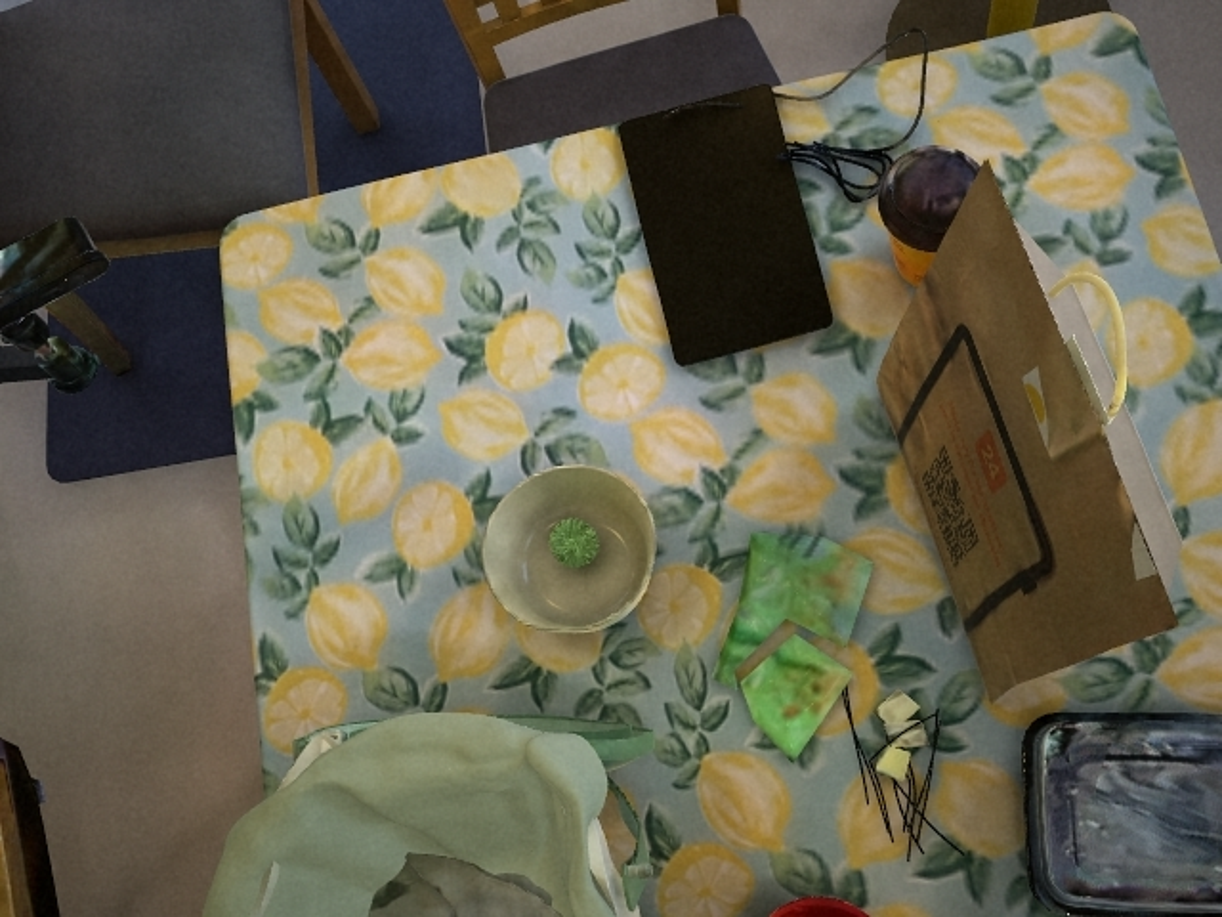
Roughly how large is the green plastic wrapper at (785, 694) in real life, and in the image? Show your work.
Real size ≈ 8.1 cm
Edge pixels: (761, 730), (817, 648)
Apparent size = √((817 - 761)² + (730 - 648)²) = 99 px
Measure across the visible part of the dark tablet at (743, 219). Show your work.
Real size ≈ 15.0 cm
Edge pixels: (645, 245), (803, 204)
Apparent size = √((803 - 645)² + (245 - 204)²) = 163 px
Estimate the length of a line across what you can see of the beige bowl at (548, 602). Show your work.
Real size ≈ 14.6 cm
Edge pixels: (481, 549), (656, 549)
Apparent size = 656 - 481 = 175 px
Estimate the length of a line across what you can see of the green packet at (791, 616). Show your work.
Real size ≈ 9.6 cm
Edge pixels: (739, 602), (851, 633)
Apparent size = √((851 - 739)² + (633 - 602)²) = 116 px
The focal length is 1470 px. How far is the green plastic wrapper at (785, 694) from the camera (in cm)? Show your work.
Distance = focal length × real size / apparent size = 1470 × 8.1 / 99 = 120.3 cm
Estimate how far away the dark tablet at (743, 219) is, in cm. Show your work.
Distance = focal length × real size / apparent size = 1470 × 15.0 / 163 = 135.3 cm
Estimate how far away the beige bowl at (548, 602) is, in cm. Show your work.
Distance = focal length × real size / apparent size = 1470 × 14.6 / 175 = 122.6 cm
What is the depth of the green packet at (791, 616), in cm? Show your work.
Distance = focal length × real size / apparent size = 1470 × 9.6 / 116 = 121.7 cm
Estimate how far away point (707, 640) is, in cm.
123.8
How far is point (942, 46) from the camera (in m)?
2.210
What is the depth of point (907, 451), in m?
1.219
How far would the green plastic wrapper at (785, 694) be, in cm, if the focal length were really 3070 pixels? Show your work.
Distance = focal length × real size / apparent size = 3070 × 8.1 / 99 = 251.2 cm
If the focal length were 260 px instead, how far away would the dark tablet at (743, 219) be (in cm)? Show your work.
Distance = focal length × real size / apparent size = 260 × 15.0 / 163 = 23.9 cm
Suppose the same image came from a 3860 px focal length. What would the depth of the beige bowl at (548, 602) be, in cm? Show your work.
Distance = focal length × real size / apparent size = 3860 × 14.6 / 175 = 322.0 cm
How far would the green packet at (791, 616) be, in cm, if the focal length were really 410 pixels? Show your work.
Distance = focal length × real size / apparent size = 410 × 9.6 / 116 = 33.9 cm
